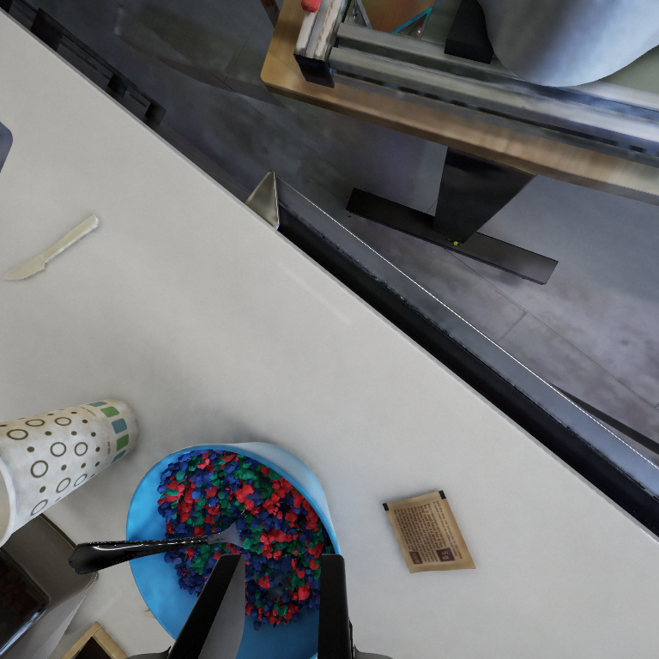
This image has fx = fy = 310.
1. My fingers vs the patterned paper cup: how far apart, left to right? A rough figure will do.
20cm to the left
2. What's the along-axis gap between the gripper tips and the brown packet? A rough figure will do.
16cm
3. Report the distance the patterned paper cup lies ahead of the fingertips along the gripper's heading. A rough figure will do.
14cm
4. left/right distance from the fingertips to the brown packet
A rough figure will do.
10cm to the right
